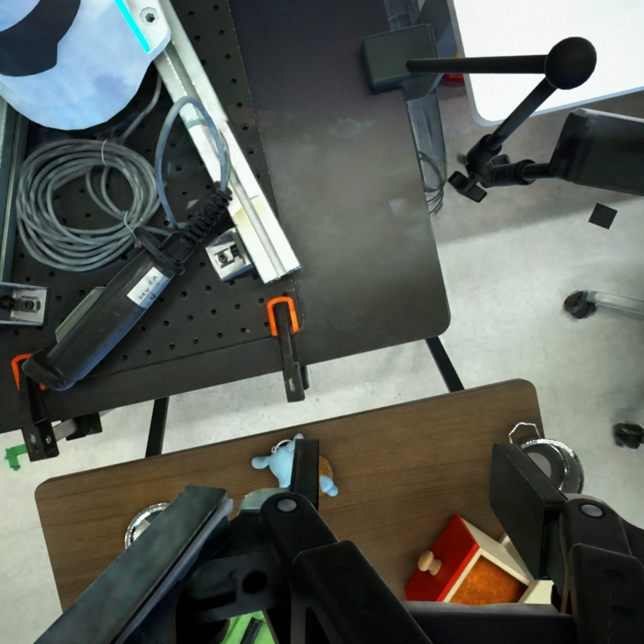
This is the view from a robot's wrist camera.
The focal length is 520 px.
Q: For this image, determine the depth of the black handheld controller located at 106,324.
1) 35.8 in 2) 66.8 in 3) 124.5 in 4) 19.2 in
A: 4
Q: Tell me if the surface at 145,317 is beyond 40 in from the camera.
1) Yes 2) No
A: 2
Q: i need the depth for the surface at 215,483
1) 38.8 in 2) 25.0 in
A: 2
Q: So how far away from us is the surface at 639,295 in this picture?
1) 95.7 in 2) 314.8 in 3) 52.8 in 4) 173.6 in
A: 3
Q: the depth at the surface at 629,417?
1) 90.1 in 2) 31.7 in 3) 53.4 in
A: 3
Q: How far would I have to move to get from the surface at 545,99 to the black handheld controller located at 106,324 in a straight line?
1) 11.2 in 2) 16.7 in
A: 2
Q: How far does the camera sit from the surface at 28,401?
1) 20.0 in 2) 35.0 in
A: 1
